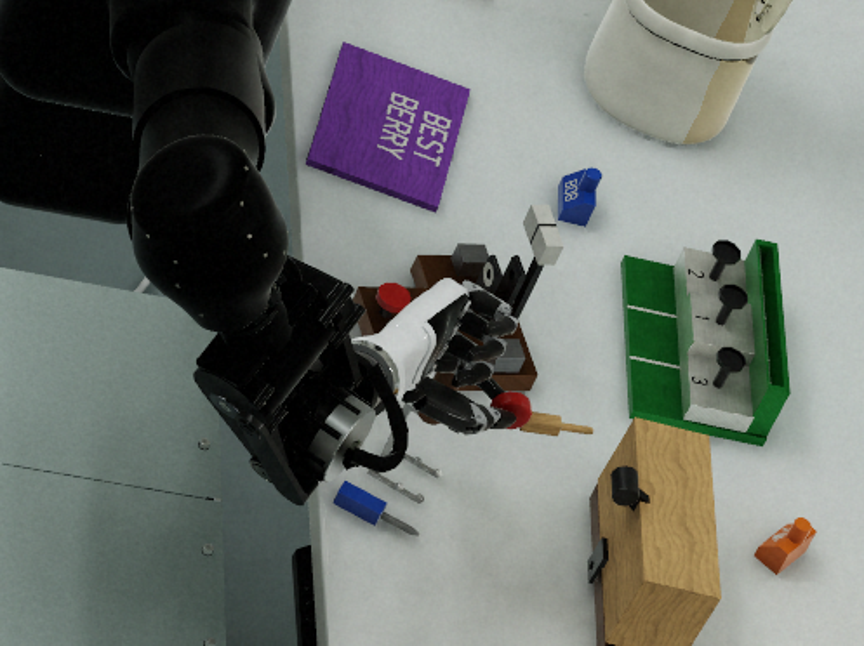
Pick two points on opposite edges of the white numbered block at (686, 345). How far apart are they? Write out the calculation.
Physical size ≈ 12.7 cm
Endpoints: (626, 349), (785, 340)
Apparent size = √((785 - 626)² + (349 - 340)²) = 159 px
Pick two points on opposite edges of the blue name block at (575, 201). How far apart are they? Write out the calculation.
Physical size ≈ 4.8 cm
Endpoints: (571, 223), (582, 168)
Apparent size = √((582 - 571)² + (223 - 168)²) = 56 px
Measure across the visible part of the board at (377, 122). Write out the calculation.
Physical size ≈ 11.3 cm
Endpoints: (323, 102), (453, 151)
Apparent size = √((453 - 323)² + (151 - 102)²) = 139 px
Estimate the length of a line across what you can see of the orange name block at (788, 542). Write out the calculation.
Physical size ≈ 5.0 cm
Endpoints: (763, 564), (811, 525)
Apparent size = √((811 - 763)² + (564 - 525)²) = 62 px
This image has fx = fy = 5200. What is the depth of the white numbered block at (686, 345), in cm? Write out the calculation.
Depth = focal length × physical size / apparent size = 5200 × 12.7 / 159 = 415.3 cm
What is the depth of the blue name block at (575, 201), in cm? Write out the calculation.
Depth = focal length × physical size / apparent size = 5200 × 4.8 / 56 = 445.7 cm
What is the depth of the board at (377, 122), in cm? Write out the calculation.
Depth = focal length × physical size / apparent size = 5200 × 11.3 / 139 = 422.7 cm
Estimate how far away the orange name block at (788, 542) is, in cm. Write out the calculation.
Depth = focal length × physical size / apparent size = 5200 × 5.0 / 62 = 419.4 cm
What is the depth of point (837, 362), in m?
4.221
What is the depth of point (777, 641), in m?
3.977
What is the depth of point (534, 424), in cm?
382.0
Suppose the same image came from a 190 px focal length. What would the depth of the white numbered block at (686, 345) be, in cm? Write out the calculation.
Depth = focal length × physical size / apparent size = 190 × 12.7 / 159 = 15.2 cm
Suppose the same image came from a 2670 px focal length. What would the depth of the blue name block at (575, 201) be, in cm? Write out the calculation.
Depth = focal length × physical size / apparent size = 2670 × 4.8 / 56 = 228.9 cm
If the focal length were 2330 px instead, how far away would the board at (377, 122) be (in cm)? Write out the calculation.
Depth = focal length × physical size / apparent size = 2330 × 11.3 / 139 = 189.4 cm
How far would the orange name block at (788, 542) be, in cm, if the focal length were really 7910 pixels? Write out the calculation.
Depth = focal length × physical size / apparent size = 7910 × 5.0 / 62 = 637.9 cm
